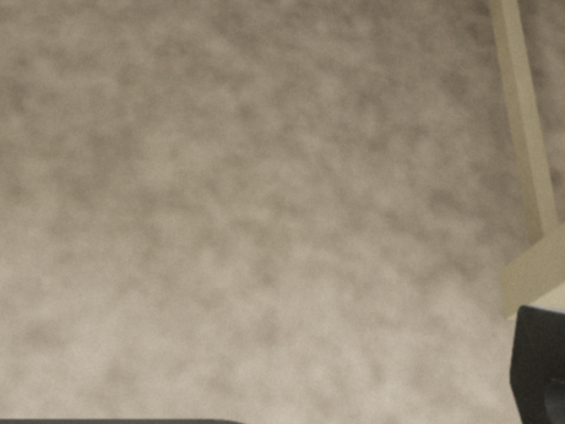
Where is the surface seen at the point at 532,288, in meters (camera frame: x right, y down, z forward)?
(0.264, 0.081, 0.877)

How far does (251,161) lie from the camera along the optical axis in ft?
3.067

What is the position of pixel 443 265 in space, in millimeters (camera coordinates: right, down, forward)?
(182, 61, 938)

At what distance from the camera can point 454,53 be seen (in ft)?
3.543

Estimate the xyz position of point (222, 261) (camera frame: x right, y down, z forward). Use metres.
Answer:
(-0.064, 0.053, 0.872)

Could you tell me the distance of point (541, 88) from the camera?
42.91 inches

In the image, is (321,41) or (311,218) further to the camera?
(321,41)

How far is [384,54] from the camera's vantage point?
105.0cm

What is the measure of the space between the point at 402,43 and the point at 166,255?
434mm

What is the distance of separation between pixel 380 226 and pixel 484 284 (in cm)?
13.5

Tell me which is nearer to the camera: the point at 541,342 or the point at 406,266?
the point at 541,342

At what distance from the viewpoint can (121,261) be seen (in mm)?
844

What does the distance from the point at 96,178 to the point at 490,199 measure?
1.529ft

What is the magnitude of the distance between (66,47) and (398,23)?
1.403 feet

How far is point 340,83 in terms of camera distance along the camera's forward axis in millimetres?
1013

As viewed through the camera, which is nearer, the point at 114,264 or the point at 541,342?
the point at 541,342

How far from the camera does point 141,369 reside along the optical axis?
80.1 cm

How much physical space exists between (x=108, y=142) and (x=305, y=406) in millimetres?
357

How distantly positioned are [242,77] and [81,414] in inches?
17.23

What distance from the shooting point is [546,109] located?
107.6cm

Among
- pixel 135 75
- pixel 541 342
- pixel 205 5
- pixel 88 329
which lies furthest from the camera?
pixel 205 5

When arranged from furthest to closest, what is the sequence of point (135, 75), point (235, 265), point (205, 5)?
1. point (205, 5)
2. point (135, 75)
3. point (235, 265)

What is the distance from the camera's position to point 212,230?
88.5 centimetres
